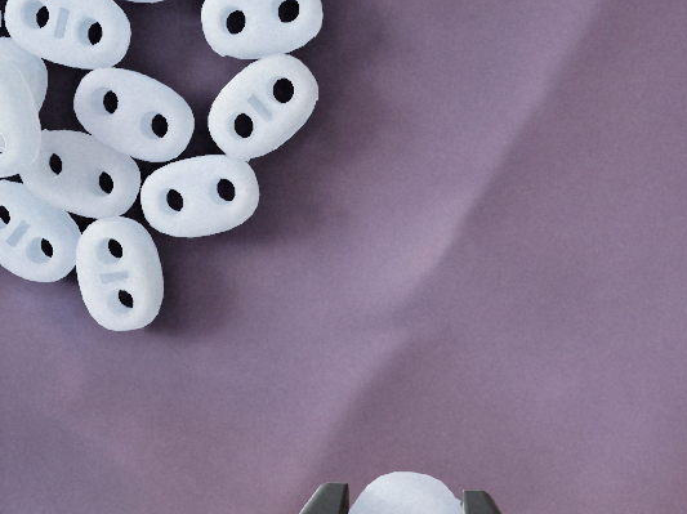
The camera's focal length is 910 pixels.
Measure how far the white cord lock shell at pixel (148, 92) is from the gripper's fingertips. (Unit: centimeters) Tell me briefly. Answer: My estimate: 10.0 cm.
